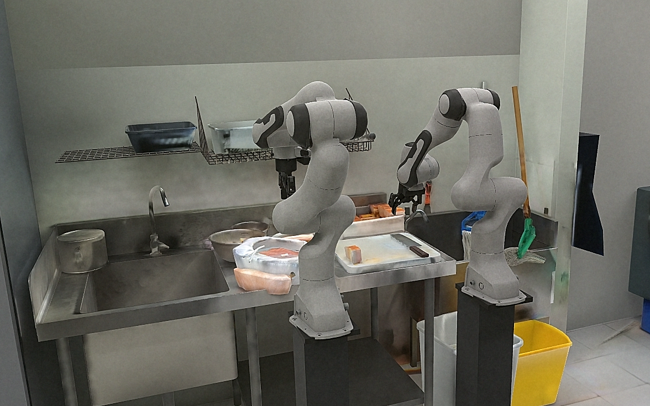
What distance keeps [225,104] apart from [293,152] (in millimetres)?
719

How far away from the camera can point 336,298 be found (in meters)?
1.717

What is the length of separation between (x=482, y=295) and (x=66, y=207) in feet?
5.672

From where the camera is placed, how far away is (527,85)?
9.565ft

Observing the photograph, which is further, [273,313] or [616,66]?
[616,66]

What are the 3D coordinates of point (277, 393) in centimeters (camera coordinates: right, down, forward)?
(-20.6, 83.1, 250.5)

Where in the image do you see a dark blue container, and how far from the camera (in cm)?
(137,135), 215.9 cm

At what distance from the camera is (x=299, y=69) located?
2609mm

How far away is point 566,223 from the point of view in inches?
112.37

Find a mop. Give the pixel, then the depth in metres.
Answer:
(515, 254), 2.711 metres

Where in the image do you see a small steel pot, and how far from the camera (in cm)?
(74, 244), 225.8 cm

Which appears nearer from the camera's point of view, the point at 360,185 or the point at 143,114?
the point at 143,114

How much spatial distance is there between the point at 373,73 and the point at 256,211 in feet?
2.821

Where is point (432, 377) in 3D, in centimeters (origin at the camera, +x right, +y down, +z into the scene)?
(45.0, 72.8, 238.8)

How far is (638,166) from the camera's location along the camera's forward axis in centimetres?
335.5

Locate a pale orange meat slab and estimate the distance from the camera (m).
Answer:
[282, 282], 1.999 m

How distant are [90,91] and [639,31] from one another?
2.879 m

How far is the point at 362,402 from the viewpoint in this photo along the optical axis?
7.910 feet

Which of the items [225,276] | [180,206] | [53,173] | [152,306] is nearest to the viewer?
[152,306]

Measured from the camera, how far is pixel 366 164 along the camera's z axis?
110.79 inches

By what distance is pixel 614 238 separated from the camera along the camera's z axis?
11.215 ft
